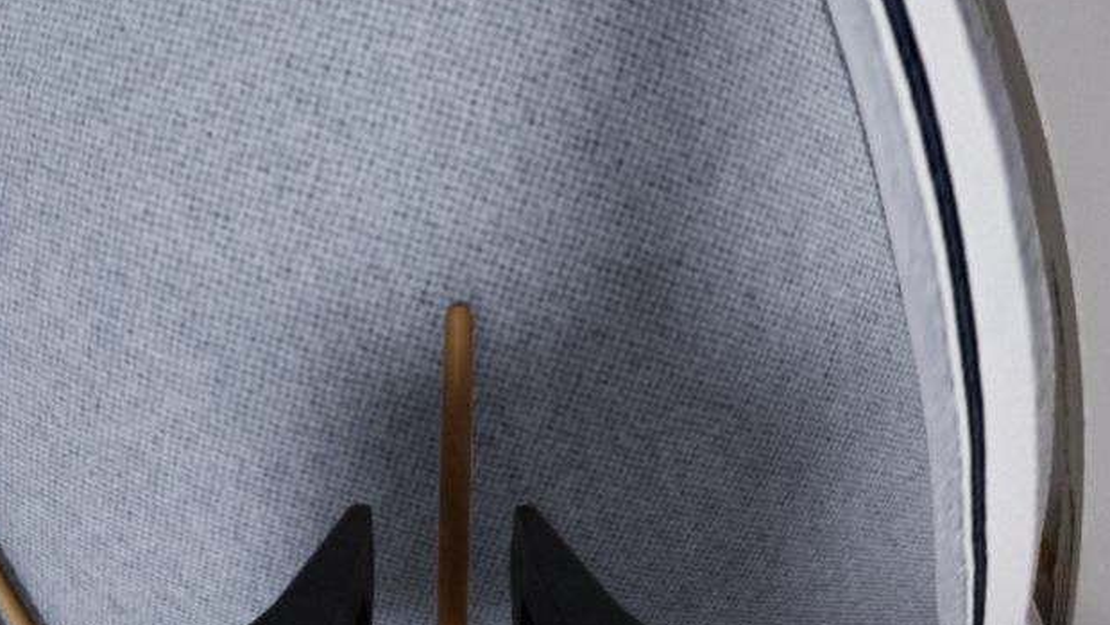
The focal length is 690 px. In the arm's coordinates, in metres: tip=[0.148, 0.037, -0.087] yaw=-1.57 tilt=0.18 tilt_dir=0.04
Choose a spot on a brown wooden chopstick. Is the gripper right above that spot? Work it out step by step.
Brown wooden chopstick: pixel (457, 403)
Going straight down, the gripper lands at: (442, 508)
Error right in the picture: about 0.003 m
Error up in the picture: about 0.020 m
Picture right, in the arm's axes = (cos(yaw), sin(yaw)) = (cos(-1.57), sin(-1.57)) = (0.001, -1.000)
Picture up, in the arm's axes = (-sin(yaw), cos(yaw)) = (1.000, 0.001)
Move = error right * picture right + error up * picture up = 0.003 * (0.001, -1.000) + 0.020 * (1.000, 0.001) = (0.020, -0.003) m
Target = tip + move = (0.148, 0.037) + (0.020, -0.003) = (0.168, 0.034) m
Length of the move = sqrt(0.020^2 + (-0.003)^2) = 0.02022 m
Lined up (within 0.02 m)? 0.02022 >= 0.02, so no
